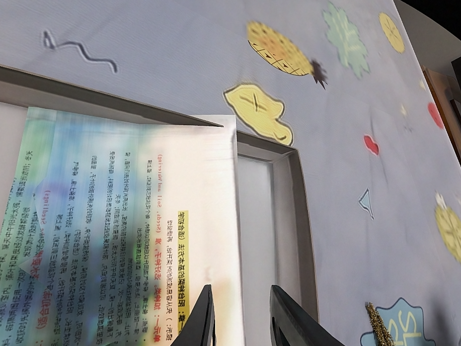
side offset from the gripper to the point at <67, 133> (centimetres) ... 11 to the left
gripper line-up move for the point at <81, 328> (centimetres) ... 9 to the left and 3 down
axial distance tip to the point at <67, 133> (centimetres) ... 5
